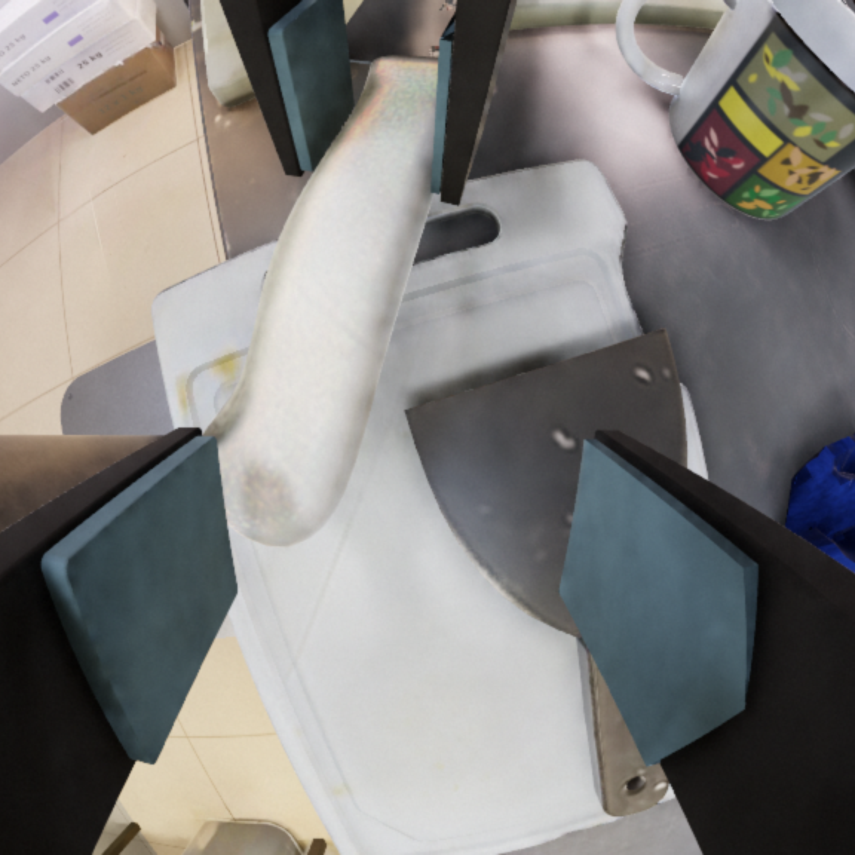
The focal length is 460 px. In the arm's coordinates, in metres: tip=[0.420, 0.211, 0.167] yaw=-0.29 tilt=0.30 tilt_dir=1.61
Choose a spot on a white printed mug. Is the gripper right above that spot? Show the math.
White printed mug: at (756, 137)
Spot straight below the gripper: (420, 474)
Error right in the picture ~ 0.134 m
Error up in the picture ~ 0.127 m
Picture right, in the arm's axes = (cos(yaw), sin(yaw)) = (cos(-0.29), sin(-0.29)) = (0.958, -0.286)
Picture up, in the arm's axes = (-sin(yaw), cos(yaw)) = (0.286, 0.958)
Move = error right * picture right + error up * picture up = 0.134 * (0.958, -0.286) + 0.127 * (0.286, 0.958) = (0.165, 0.083) m
Target = tip + move = (0.420, 0.211) + (0.165, 0.083) = (0.585, 0.294) m
Length of the move = sqrt(0.165**2 + 0.083**2) = 0.185 m
Lined up (within 0.02 m)? 0.185 >= 0.02, so no
